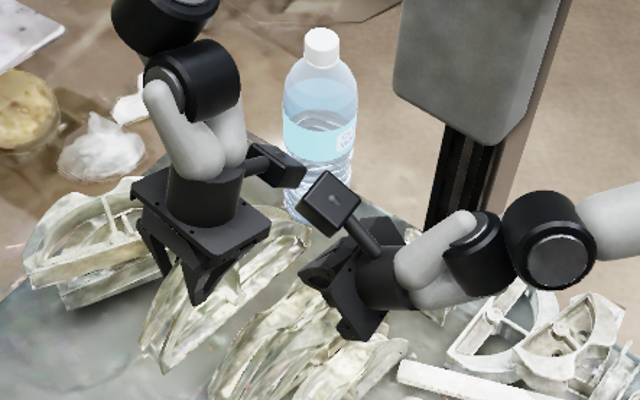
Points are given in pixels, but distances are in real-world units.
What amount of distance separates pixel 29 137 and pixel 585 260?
6.056 feet

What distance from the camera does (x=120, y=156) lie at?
221.1 centimetres

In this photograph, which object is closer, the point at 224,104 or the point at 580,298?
the point at 224,104

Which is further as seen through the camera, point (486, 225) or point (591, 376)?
point (591, 376)

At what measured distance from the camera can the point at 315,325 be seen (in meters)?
0.83

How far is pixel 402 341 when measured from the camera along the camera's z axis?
2.809ft

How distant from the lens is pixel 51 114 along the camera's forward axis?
2237 millimetres

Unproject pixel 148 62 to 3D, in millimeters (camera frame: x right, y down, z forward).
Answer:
(-125, -99, 610)

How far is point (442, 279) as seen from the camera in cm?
70.9

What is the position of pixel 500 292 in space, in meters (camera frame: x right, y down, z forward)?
(0.151, 0.077, 0.711)

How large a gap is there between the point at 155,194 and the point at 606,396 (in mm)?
495

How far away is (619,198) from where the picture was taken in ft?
2.12

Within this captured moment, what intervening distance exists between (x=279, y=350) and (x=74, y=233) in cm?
26.4

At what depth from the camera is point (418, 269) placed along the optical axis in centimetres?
69.6

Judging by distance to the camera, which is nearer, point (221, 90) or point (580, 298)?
point (221, 90)

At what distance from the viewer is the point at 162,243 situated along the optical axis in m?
0.67

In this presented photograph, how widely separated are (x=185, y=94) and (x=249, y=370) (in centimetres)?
32.2
